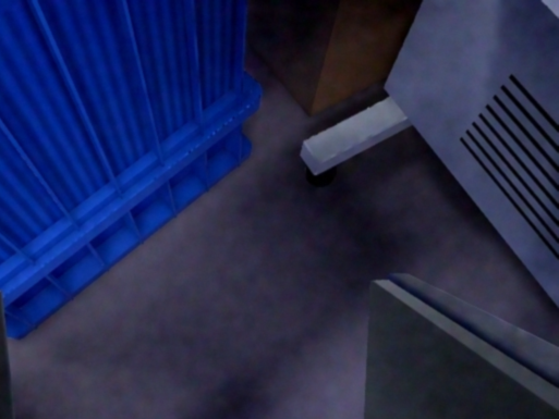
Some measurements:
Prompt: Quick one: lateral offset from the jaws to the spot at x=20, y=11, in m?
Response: Left by 0.139 m

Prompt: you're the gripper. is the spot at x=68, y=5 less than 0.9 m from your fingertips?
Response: Yes

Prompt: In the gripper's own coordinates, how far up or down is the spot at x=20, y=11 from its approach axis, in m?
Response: Up by 0.150 m

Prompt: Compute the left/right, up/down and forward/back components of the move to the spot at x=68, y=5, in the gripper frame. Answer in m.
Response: Left by 0.107 m / up by 0.163 m / forward by 0.400 m

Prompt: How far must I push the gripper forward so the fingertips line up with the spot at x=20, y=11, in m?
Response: 0.369 m

